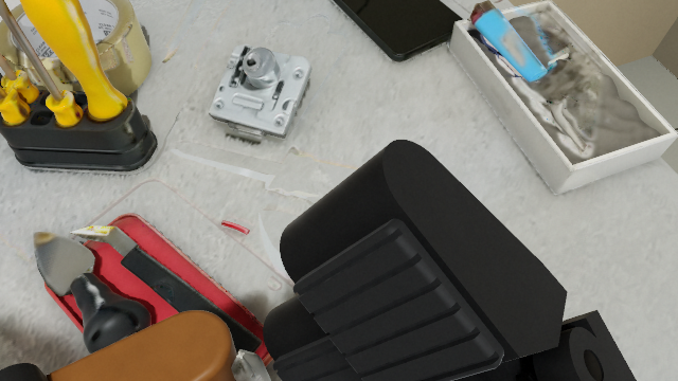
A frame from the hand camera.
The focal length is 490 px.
Prompt: What distance separates the silver door lock near x=250, y=85 from the camera, in inches? Just the number.
Response: 15

Prompt: Any idea how far the spot at pixel x=70, y=60 is from the light blue lighter near x=488, y=20, in inches? Just the number.
Response: 12

Prompt: The spot at pixel x=70, y=60 is how far from the camera, in inches? Just the number.
Response: 11

Prompt: Let me know whether the light blue lighter near x=488, y=20 is farther from the camera than 28 inches.
Response: No

Prompt: Identify the one closer to the camera: the black screwdriver stand near x=76, y=148 or the spot at pixel x=200, y=361.
Response: spot at pixel x=200, y=361

Prompt: Which is the more faraway one, the spot at pixel x=53, y=287 or the spot at pixel x=299, y=323?
Response: spot at pixel x=53, y=287

Prompt: Any idea how far the black screwdriver stand near x=76, y=148 is from the big yellow screwdriver near x=76, y=41, in inches? Just the number.
Response: 3

